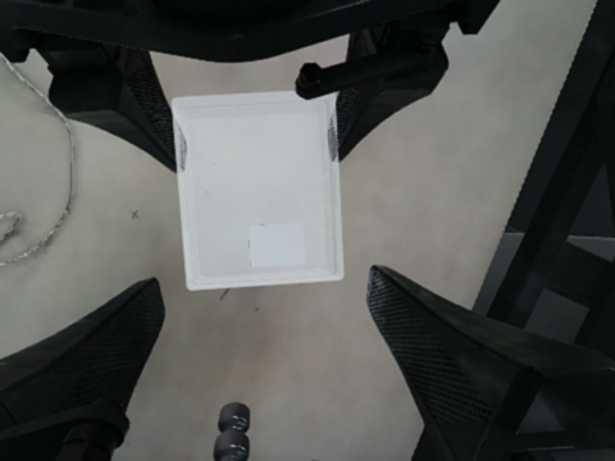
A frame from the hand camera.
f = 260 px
Estimate, in the real 3D scene, the distance from the spot at pixel (573, 213) to the spot at pixel (71, 39). Give it in inches. Round it. Use a full sentence.

A straight line from the spot at pixel (573, 213) to the spot at pixel (71, 39) would be 15 inches long.

Let me know whether the spot at pixel (117, 76) is farther from the camera than 1.7 inches. Write 1 for yes and 0 for no.

1

Looking at this photo, is the translucent case seen at (247, 151) or the spot at pixel (71, 39) farther from where the picture was taken? Use a full sentence.

Between the translucent case seen at (247, 151) and the spot at pixel (71, 39), the one lying at greater depth is the translucent case seen at (247, 151).

Which one is farther, camera-wise: the spot at pixel (221, 27) or the spot at pixel (154, 334)? Use a full sentence.

From the camera's viewpoint, the farther of the spot at pixel (221, 27) and the spot at pixel (154, 334) is the spot at pixel (154, 334).

What's the depth of the spot at pixel (160, 109) in this frame, in inches? Round it. Use a full sentence.

Measured from the camera, the spot at pixel (160, 109) is 5 inches away.

Which is more close to camera, the spot at pixel (204, 361) or the spot at pixel (573, 213)? Use a full sentence.

Looking at the spot at pixel (204, 361) and the spot at pixel (573, 213), the camera sits closer to the spot at pixel (204, 361).

How much distance lies between the spot at pixel (160, 109) and the translucent case seen at (247, 151), point to point, in inches? Round it. Use a full sentence.

Measured point to point, the spot at pixel (160, 109) and the translucent case seen at (247, 151) are 2 inches apart.

